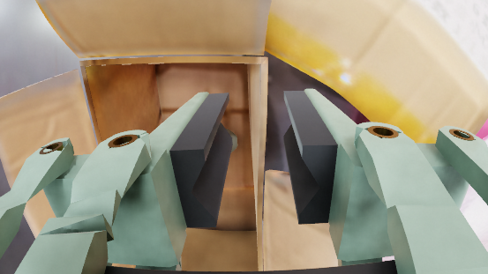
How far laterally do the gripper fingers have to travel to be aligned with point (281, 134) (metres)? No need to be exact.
0.02 m right

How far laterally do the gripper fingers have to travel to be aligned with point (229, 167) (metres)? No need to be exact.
0.03 m left

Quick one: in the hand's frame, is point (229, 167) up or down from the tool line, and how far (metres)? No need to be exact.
0.09 m down

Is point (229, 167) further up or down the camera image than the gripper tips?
Down

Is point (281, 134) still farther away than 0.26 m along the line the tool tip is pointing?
No

